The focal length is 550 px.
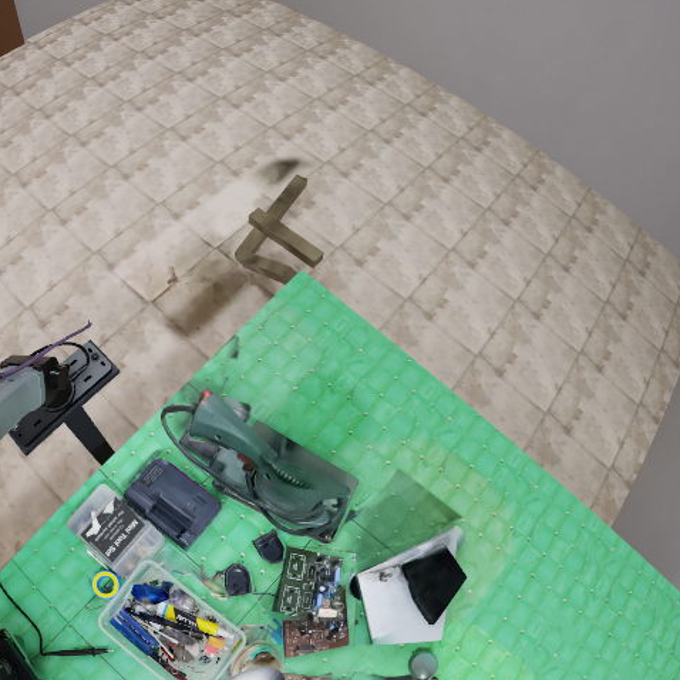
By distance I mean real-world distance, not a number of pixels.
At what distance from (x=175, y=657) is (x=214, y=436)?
1.045 feet

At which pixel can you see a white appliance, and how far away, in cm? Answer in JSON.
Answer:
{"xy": [421, 585], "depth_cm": 69.6}

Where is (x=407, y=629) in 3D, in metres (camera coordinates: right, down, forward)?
(0.099, 0.394, 0.674)

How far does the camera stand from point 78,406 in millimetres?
799

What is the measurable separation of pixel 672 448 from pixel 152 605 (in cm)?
168.3

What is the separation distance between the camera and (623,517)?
1.59 meters

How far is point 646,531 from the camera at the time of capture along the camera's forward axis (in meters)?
1.38

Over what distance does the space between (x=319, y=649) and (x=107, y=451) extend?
61.9cm

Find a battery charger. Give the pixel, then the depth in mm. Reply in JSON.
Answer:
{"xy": [188, 517], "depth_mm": 722}

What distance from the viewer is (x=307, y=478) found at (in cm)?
68.8

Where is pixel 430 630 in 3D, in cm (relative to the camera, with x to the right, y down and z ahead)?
(13.2, 39.9, 67.7)

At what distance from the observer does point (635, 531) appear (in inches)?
56.88

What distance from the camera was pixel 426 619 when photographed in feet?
2.23

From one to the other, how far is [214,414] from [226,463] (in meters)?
0.08

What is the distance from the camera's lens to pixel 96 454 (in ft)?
3.31

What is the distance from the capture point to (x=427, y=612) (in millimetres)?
678
